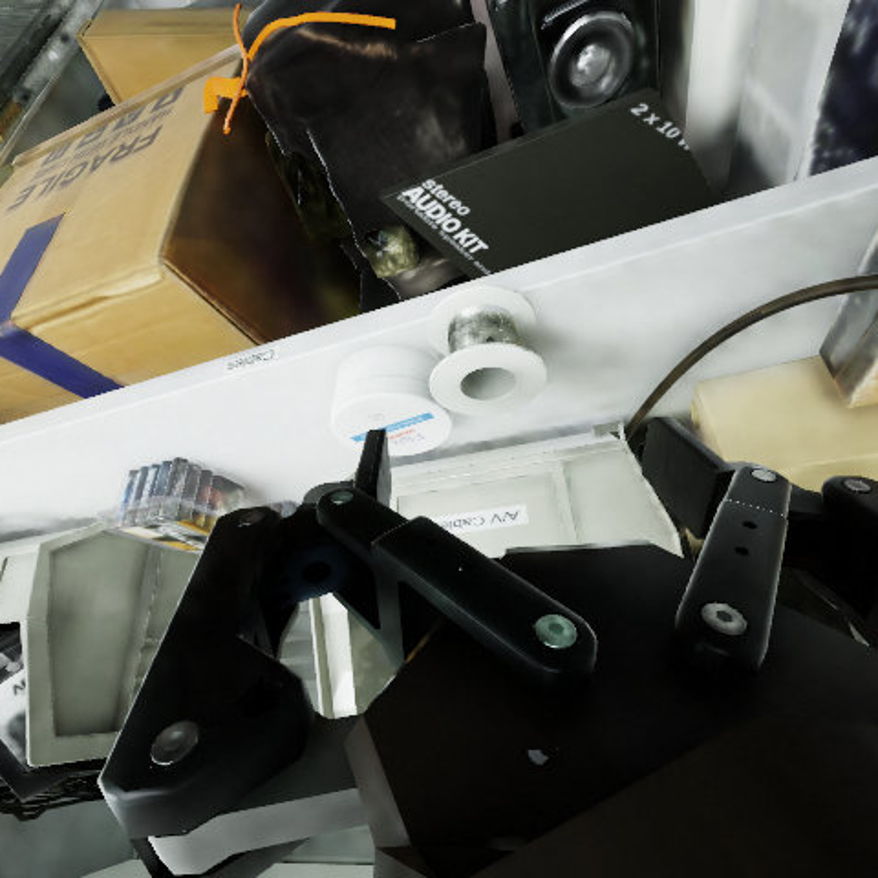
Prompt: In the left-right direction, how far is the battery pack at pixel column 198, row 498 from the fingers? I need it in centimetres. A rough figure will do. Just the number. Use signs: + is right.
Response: -19

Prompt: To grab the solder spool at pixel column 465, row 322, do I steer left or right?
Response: left

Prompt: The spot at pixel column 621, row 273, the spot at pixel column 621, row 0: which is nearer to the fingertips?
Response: spot at pixel column 621, row 273

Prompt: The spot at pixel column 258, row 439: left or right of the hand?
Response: left

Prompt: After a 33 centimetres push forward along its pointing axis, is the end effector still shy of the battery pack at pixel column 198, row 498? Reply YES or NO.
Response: NO

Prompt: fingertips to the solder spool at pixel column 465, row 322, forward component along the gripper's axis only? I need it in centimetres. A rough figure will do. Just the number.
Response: 6

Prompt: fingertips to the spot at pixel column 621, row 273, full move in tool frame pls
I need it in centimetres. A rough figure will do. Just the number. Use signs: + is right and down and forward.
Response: [6, -5, 6]

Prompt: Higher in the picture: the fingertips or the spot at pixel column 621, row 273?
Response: the spot at pixel column 621, row 273

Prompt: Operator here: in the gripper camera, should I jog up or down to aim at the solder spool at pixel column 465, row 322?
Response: up

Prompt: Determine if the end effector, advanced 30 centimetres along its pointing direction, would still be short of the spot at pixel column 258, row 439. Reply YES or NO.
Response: NO

